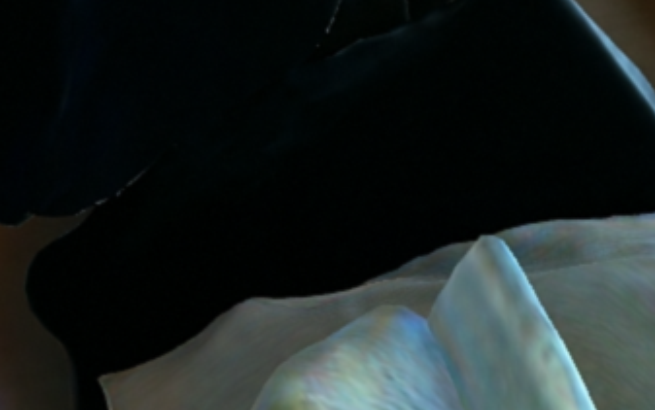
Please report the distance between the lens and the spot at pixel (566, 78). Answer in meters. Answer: Around 0.31 m.
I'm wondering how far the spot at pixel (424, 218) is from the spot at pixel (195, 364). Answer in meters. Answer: roughly 0.09 m
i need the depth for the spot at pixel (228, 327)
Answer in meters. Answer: The spot at pixel (228, 327) sits about 0.27 m away.
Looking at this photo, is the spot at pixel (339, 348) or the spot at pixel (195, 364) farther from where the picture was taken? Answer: It would be the spot at pixel (195, 364).
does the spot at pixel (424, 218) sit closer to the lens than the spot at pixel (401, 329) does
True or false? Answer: False
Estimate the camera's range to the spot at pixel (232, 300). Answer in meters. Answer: Roughly 0.29 m from the viewpoint.
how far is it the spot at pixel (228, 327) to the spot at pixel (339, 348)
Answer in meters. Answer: Somewhere around 0.11 m.
